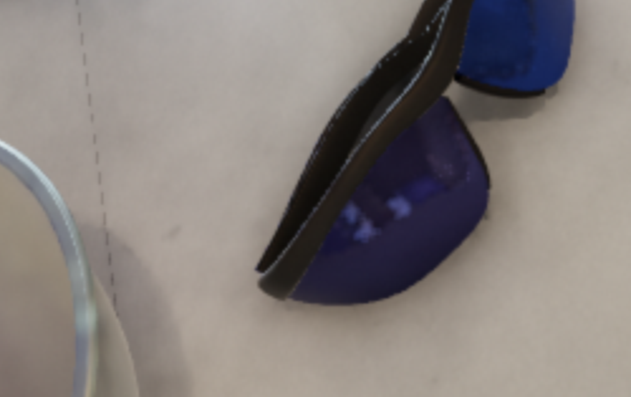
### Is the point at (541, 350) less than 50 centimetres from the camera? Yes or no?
yes

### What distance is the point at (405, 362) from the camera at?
~35.1 centimetres

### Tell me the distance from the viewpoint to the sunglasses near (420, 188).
~34.4 centimetres

